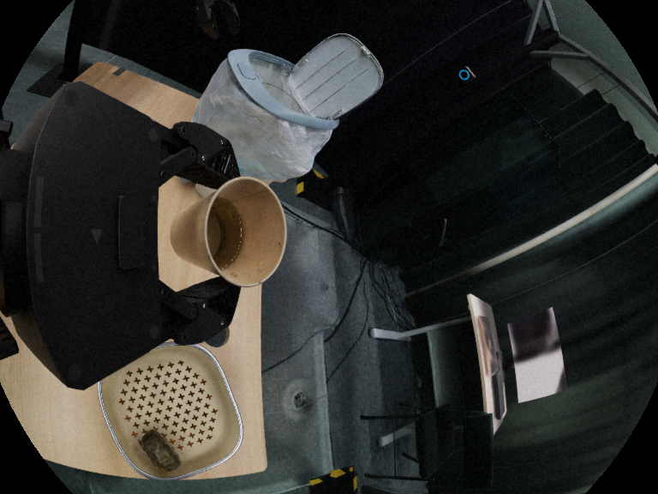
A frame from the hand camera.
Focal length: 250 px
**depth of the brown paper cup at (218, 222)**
Measured from the camera, the brown paper cup at (218, 222) is 18.5cm away.

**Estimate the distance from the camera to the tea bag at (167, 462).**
The distance between the lens and the tea bag at (167, 462) is 12.4cm.

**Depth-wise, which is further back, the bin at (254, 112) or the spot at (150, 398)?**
Between the bin at (254, 112) and the spot at (150, 398), the one lying at greater depth is the bin at (254, 112).

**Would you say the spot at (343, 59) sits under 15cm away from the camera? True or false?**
false

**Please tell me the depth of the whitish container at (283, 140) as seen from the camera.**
In camera coordinates, the whitish container at (283, 140) has a depth of 32.0cm.

